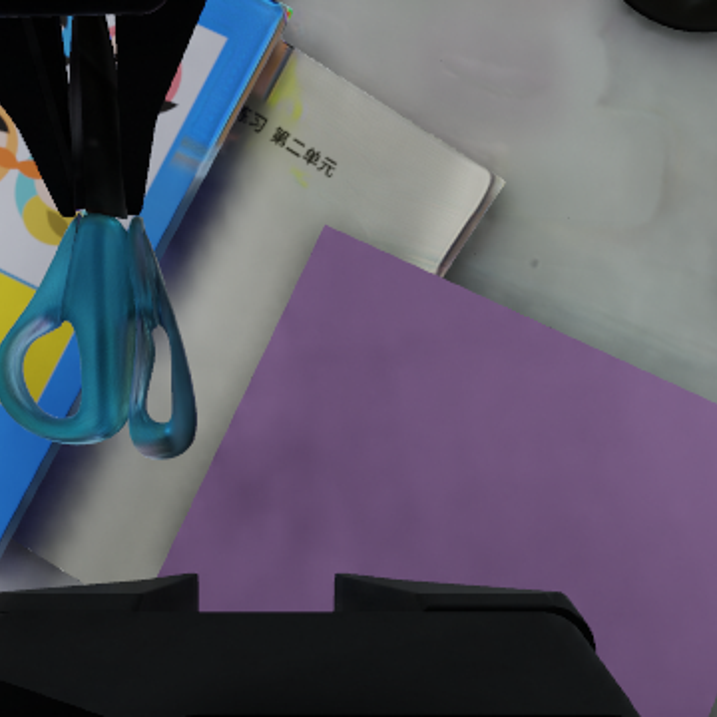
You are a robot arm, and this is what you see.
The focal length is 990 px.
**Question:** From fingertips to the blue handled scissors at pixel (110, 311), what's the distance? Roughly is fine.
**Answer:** Close to 8 cm.

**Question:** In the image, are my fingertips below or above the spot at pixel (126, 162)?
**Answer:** The fingertips appear below the spot at pixel (126, 162) in the image.

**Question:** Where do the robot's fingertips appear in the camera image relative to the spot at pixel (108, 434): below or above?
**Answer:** In the camera image, the robot's fingertips are below the spot at pixel (108, 434).

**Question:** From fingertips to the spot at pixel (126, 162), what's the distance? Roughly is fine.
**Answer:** Close to 10 cm.

